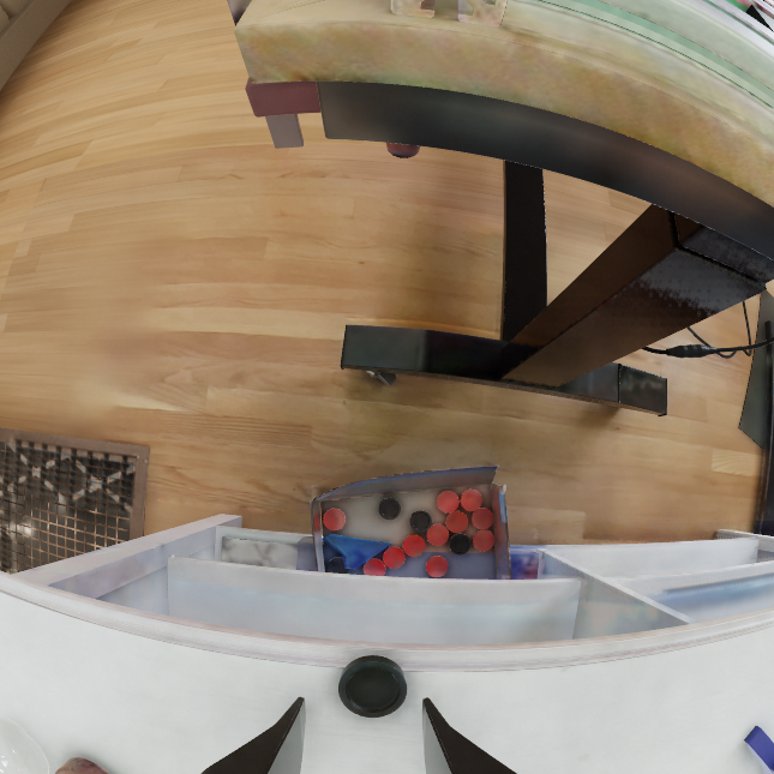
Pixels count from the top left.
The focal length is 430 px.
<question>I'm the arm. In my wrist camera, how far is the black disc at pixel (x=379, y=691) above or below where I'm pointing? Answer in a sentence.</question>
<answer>Moving 4 mm up aligns it.</answer>
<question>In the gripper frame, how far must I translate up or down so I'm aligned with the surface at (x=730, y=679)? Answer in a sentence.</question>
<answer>It's 33 mm down.</answer>
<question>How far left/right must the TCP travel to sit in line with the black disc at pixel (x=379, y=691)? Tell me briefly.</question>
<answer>Should be 7 mm right.</answer>
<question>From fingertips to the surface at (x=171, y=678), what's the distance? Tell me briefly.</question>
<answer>103 mm away.</answer>
